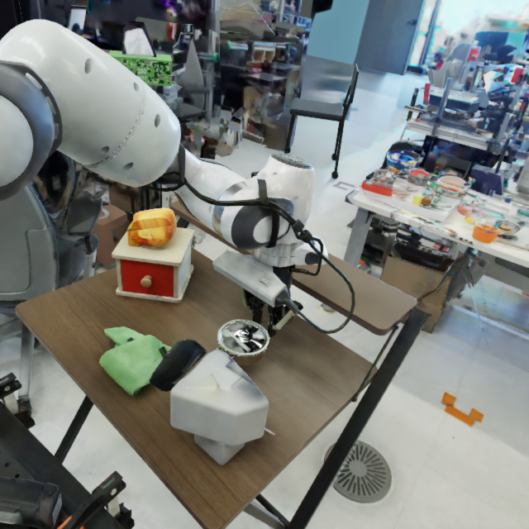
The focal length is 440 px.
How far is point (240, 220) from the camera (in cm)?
61.4
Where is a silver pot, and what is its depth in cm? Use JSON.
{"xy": [241, 361], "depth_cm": 78.6}
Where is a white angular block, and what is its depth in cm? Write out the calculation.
Pixel: (219, 390)
Edge pixels: (167, 353), (247, 442)
Size in pixels = sqrt((247 - 167)^2 + (442 - 353)^2) = 120 px
Physical size: about 18.5 cm
Depth = focal length * physical size / size in pixels = 440 * 18.5 / 120 = 67.8 cm
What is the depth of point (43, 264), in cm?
130.5
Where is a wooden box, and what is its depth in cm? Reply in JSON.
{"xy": [145, 264], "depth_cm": 93.7}
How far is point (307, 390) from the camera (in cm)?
81.2
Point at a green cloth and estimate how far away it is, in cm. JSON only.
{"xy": [135, 364], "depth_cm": 77.8}
